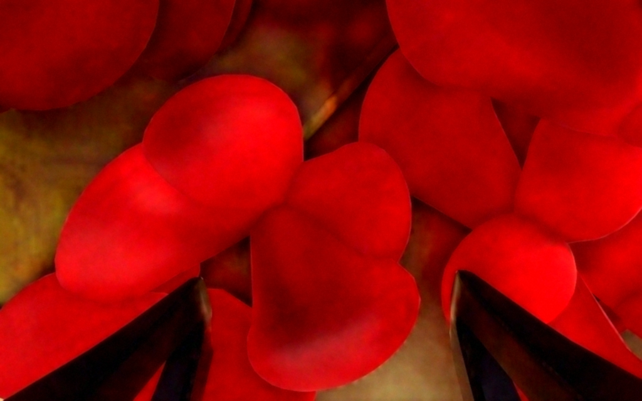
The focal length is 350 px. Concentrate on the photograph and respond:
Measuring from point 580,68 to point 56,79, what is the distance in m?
0.112

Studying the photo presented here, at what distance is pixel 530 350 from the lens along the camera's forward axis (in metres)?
0.061

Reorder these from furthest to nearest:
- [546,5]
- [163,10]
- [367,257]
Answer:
[367,257] → [163,10] → [546,5]

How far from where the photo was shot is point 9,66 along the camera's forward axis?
0.078m

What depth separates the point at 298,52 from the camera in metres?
0.131

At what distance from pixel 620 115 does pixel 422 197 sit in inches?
2.46

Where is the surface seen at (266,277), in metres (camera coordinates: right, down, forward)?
(-0.018, 0.026, 0.117)

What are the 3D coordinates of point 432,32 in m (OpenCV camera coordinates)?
(0.023, -0.035, 0.073)

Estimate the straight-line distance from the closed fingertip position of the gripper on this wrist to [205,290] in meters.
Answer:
0.035

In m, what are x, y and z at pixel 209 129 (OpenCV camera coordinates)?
(-0.032, -0.020, 0.101)

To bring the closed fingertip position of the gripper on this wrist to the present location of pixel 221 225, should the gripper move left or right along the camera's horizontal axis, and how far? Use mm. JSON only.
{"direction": "left", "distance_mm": 35}

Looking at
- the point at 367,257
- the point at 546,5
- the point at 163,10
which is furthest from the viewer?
the point at 367,257

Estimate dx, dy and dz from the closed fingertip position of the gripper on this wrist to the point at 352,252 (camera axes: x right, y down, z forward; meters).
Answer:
(0.009, -0.010, 0.014)

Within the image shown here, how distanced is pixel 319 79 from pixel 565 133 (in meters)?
0.081

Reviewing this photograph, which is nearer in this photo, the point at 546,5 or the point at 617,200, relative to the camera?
the point at 546,5

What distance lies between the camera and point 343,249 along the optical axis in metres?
0.114

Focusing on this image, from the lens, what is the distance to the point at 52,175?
0.465 feet

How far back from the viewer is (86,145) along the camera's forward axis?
140mm

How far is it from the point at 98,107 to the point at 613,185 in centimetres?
17.5

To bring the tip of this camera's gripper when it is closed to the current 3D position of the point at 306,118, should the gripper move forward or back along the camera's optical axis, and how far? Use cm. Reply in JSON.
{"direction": "forward", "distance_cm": 3.5}

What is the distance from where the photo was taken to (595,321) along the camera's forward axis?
0.124m

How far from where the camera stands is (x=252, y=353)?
116mm

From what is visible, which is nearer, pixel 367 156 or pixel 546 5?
pixel 546 5

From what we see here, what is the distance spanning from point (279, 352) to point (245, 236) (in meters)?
0.041

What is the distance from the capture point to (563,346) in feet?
0.202

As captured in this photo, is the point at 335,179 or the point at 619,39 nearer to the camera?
the point at 619,39

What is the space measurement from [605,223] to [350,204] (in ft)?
0.254
